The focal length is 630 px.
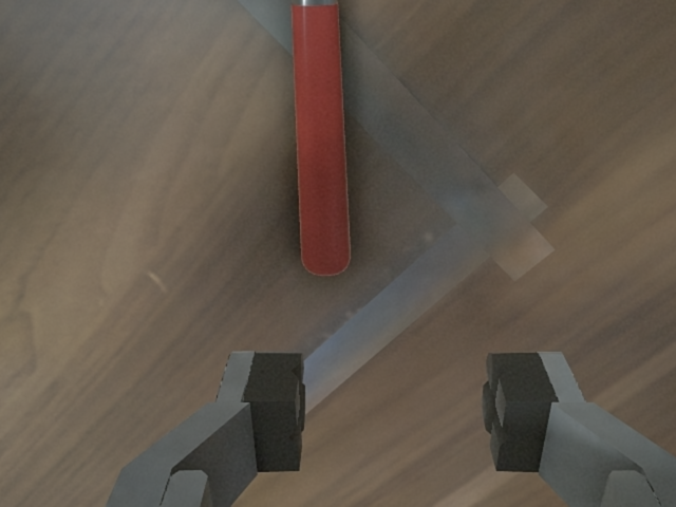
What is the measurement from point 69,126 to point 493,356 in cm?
15.0

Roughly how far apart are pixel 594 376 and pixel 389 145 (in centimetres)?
12.6

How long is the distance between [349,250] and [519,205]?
60mm

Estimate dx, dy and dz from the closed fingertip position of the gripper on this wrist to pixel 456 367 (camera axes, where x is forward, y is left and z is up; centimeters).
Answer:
(10.8, -3.4, -1.8)

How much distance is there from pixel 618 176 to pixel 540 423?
0.121 metres

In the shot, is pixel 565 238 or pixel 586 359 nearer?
pixel 565 238

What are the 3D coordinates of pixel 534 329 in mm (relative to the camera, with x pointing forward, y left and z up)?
(233, -74, -28)

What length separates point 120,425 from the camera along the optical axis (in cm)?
25.4

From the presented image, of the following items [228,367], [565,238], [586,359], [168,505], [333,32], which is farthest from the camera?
[586,359]

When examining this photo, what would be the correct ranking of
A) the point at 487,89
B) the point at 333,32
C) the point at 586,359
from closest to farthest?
the point at 333,32, the point at 487,89, the point at 586,359

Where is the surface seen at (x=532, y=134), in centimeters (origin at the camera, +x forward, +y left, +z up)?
(19.9, -6.3, 3.8)

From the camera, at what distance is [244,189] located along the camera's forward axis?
208 millimetres

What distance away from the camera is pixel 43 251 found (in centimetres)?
21.9

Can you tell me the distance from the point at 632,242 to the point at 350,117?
108 mm

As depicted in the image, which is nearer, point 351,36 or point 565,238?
point 351,36

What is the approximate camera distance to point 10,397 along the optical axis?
248 millimetres

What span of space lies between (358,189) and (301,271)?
0.037 m

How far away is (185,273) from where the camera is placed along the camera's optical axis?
222mm

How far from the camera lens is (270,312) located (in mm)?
230

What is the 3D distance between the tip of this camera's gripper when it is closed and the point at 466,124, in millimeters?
97

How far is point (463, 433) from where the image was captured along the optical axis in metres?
0.256

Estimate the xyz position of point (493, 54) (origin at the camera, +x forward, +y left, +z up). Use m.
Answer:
(0.188, -0.047, 0.060)

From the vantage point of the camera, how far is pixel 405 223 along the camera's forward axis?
0.213 meters

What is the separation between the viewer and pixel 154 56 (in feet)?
0.619

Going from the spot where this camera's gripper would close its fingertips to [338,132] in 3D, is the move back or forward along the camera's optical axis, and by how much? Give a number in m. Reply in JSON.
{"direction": "forward", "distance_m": 0.053}

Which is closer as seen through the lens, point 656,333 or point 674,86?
point 674,86

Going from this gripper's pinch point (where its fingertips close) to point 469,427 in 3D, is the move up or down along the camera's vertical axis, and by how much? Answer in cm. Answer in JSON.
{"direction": "down", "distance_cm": 4.6}
